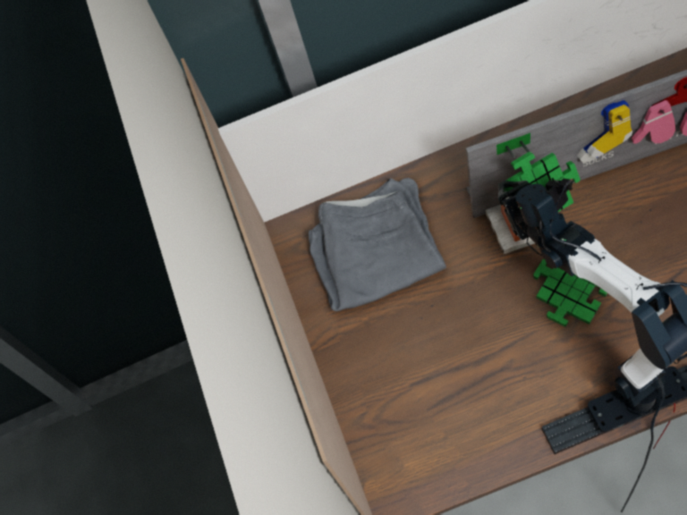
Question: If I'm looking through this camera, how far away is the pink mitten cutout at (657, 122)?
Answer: Roughly 2.06 m

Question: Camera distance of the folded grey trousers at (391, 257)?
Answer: Roughly 2.18 m

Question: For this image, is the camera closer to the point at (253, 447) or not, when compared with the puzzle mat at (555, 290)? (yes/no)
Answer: Yes

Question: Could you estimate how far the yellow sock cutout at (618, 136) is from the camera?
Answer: Roughly 2.04 m

